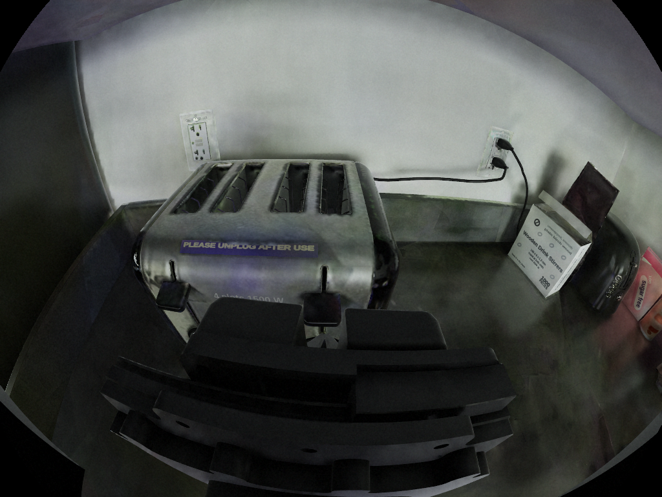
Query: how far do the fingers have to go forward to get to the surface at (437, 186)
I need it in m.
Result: Around 0.370 metres to go.
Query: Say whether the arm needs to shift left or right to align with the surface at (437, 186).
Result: Right, judging by the image.
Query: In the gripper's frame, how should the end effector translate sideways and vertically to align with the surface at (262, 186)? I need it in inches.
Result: The gripper should go 3.3 inches to the left and 1.8 inches up.
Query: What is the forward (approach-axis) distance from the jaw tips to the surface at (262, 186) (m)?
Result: Still 0.172 metres.
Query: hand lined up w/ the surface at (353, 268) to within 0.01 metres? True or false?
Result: false
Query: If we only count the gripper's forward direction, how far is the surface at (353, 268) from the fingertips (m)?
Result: Approximately 0.069 metres.
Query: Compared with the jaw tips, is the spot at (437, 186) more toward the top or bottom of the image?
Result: The spot at (437, 186) is closer to the top edge than the jaw tips.
